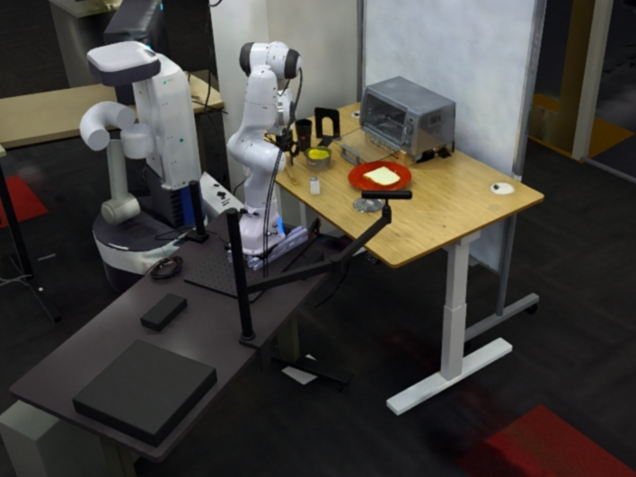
### i need the depth for the black bookend at <318, 115>
Options: 3.47m | 1.68m | 7.15m | 0.82m
3.47m

### If you stretched a string from the grey toaster oven at <396, 123> straight to the black bookend at <318, 115>, how long would it be?
Options: 0.35m | 0.54m | 0.82m | 1.26m
0.35m

### Depth estimate for the pot at <325, 163>, please.
Options: 0.61m | 1.07m | 3.27m | 1.87m
3.27m

